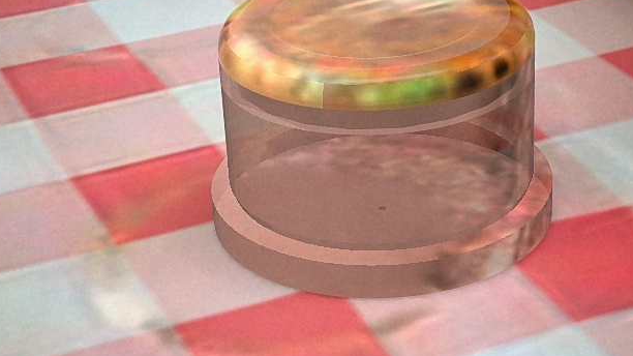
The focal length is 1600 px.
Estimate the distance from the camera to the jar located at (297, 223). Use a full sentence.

The distance from the camera to the jar located at (297, 223) is 36.6 centimetres.

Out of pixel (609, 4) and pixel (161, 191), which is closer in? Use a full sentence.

Looking at pixel (609, 4) and pixel (161, 191), the camera sits closer to pixel (161, 191).

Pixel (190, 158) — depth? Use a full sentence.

Along the camera's viewing axis, pixel (190, 158) is 43.1 centimetres out.

